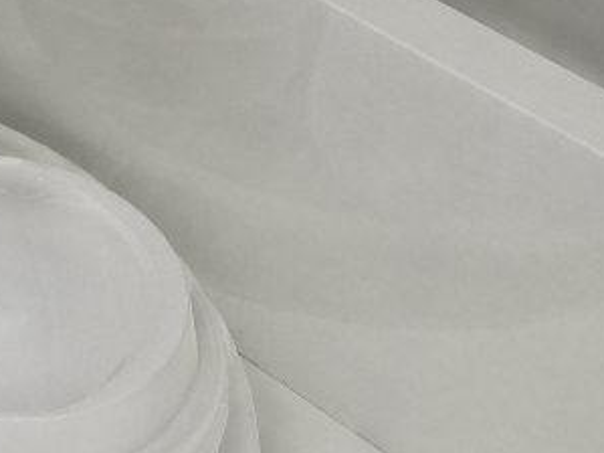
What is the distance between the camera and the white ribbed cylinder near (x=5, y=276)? 298 mm
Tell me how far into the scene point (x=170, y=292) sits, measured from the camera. 296 mm
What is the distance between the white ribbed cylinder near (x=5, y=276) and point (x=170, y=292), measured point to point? 31 mm
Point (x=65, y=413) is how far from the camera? 267 mm
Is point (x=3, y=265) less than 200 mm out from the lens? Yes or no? no
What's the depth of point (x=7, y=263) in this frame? 300 mm
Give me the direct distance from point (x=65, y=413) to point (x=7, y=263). 44 mm
